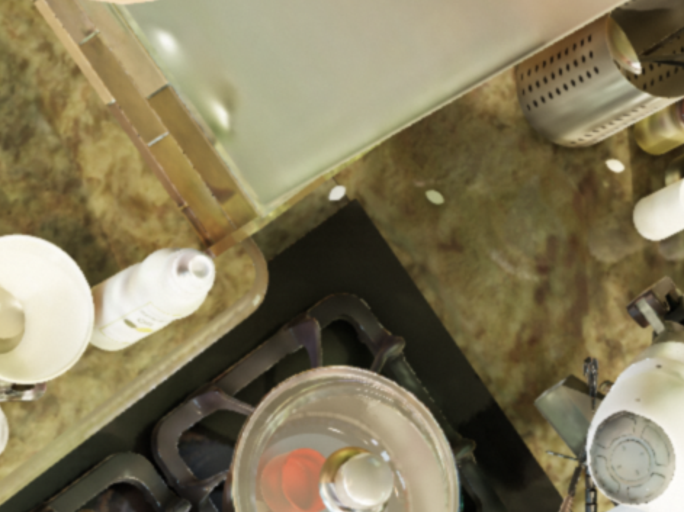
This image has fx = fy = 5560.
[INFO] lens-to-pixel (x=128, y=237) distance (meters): 4.28
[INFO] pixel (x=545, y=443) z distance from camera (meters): 4.57
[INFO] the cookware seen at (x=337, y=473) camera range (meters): 4.29
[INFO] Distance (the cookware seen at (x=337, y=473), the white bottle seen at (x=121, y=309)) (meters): 0.24
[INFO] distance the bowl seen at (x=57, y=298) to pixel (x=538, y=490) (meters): 0.53
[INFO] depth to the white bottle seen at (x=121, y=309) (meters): 4.16
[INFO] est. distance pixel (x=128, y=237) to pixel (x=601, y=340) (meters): 0.51
